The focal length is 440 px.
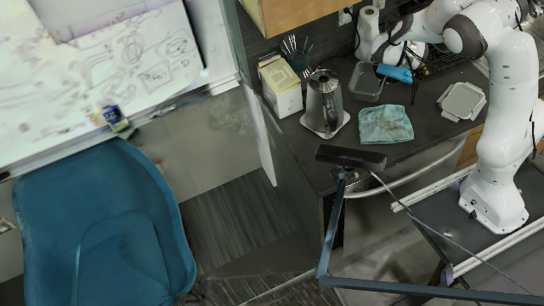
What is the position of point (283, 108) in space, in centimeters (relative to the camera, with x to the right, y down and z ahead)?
(4.7, -18.1, 179.0)

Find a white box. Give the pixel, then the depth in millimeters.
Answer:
[280,90], 1716 millimeters

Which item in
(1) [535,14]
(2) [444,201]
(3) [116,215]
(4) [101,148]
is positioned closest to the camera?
(2) [444,201]

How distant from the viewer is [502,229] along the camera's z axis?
4.619 ft

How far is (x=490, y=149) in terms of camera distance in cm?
116.0

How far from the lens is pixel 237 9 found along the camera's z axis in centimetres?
161.2

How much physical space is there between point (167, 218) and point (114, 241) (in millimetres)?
297

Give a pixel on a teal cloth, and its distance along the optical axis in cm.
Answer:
(392, 116), 175.8 cm

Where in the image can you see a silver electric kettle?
[320, 105]

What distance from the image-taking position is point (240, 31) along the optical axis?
168.9 centimetres

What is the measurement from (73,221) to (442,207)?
5.579ft

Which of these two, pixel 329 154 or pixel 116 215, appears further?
pixel 116 215

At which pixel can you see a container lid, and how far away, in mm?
[465,100], 1773 mm

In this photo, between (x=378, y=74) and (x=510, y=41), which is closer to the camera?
(x=510, y=41)

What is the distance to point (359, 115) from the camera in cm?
178.2

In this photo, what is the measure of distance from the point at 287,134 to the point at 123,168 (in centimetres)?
85.5

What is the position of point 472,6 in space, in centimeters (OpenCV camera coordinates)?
(49.1, -36.0, 108.0)

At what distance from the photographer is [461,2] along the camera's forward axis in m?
1.129

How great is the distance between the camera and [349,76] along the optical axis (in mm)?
1931

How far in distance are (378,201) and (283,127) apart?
52.5 centimetres

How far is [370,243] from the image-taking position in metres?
2.258
